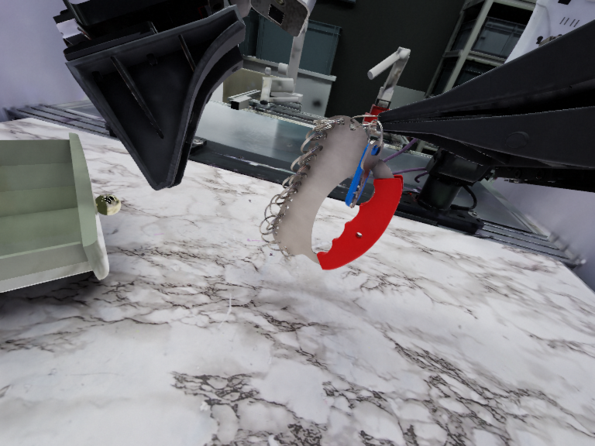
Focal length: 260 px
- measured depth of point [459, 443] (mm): 202
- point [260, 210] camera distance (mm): 422
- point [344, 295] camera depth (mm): 306
